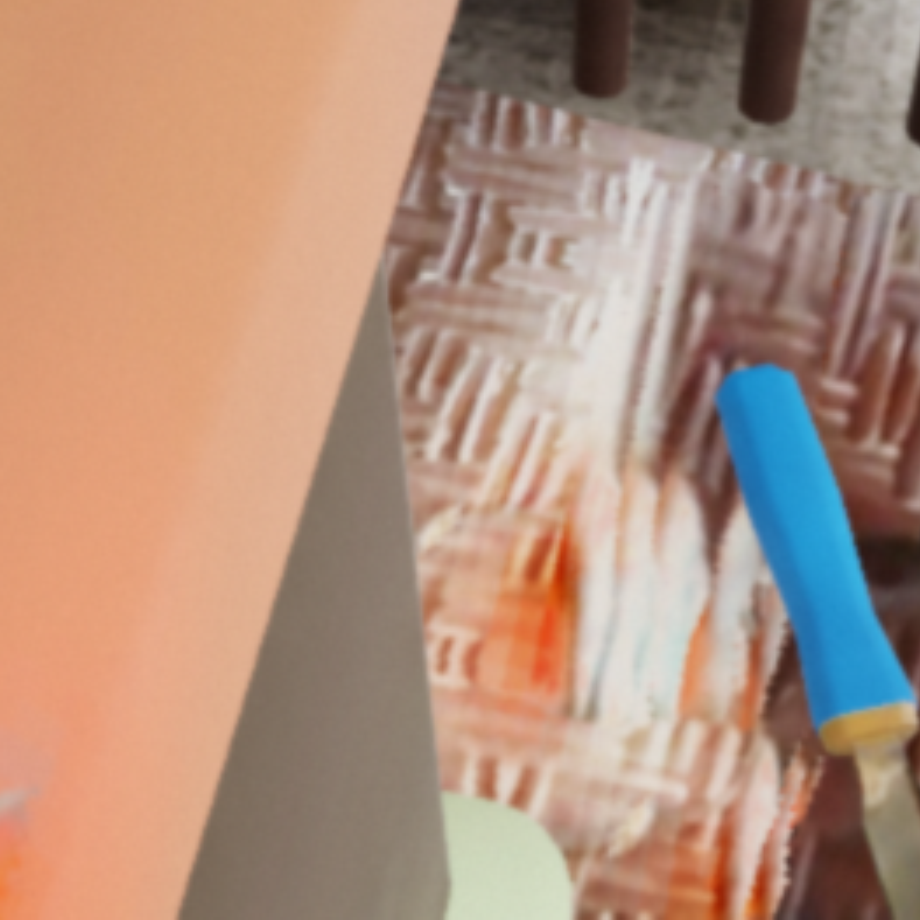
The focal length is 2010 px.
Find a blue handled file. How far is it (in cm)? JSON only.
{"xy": [753, 414], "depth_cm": 49.2}
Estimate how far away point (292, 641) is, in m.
0.21
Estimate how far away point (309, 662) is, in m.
0.22
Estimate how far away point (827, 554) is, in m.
0.47
